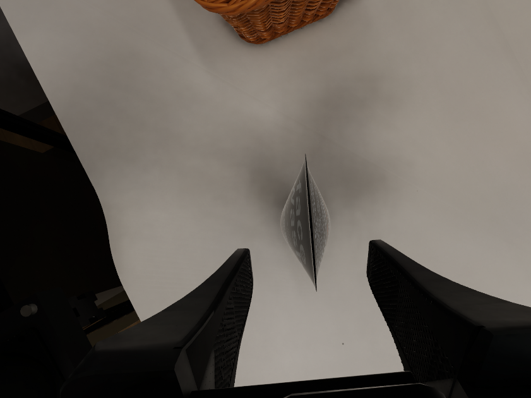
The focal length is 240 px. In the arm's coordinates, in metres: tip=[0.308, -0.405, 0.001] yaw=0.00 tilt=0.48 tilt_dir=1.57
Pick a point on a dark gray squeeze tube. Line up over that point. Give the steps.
Dark gray squeeze tube: at (302, 222)
Going straight down, the gripper lands at: (307, 254)
Offset right in the image ≈ -0.002 m
Offset up in the image ≈ 0.020 m
Image right, in the arm's axes = (cos(yaw), sin(yaw)) = (cos(0.00), sin(0.00)) = (1.000, 0.000)
Image up, in the arm's axes = (-sin(yaw), cos(yaw)) = (0.000, 1.000)
Move = offset right × image right + offset up × image up = -0.002 × (1.000, 0.000) + 0.020 × (0.000, 1.000) = (-0.002, 0.020) m
New position = tip + move = (0.308, -0.405) + (-0.002, 0.020) = (0.306, -0.385) m
Distance to move = √((-0.002)² + 0.020²) = 0.02010 m
Already lined up (within 0.02 m)? 0.02010 ≥ 0.02, so no
